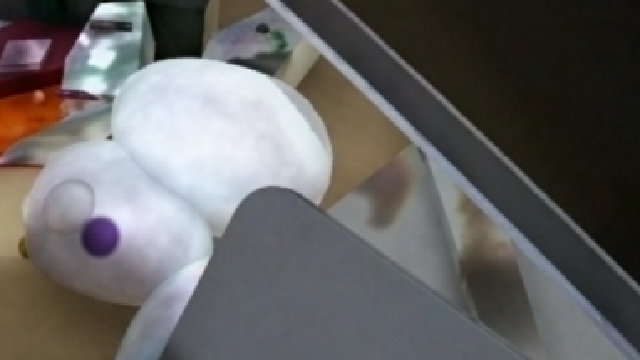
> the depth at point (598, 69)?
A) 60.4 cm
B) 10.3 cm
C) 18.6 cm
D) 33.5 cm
D
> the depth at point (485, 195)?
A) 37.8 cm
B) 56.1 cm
A
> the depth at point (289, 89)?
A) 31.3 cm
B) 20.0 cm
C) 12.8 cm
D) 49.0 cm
D
